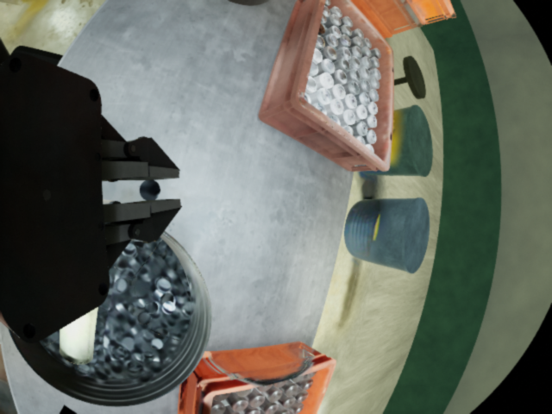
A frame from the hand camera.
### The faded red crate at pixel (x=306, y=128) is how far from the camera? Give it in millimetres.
447 mm.

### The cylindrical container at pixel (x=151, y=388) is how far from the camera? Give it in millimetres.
192 mm.

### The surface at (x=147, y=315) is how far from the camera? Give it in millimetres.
217 mm.

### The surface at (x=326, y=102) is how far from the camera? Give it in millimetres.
424 mm.

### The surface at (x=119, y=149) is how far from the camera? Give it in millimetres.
99 mm.

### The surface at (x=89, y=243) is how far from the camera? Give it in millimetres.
63 mm.

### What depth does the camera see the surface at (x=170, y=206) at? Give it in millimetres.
144 mm.

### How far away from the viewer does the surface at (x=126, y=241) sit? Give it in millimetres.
106 mm.

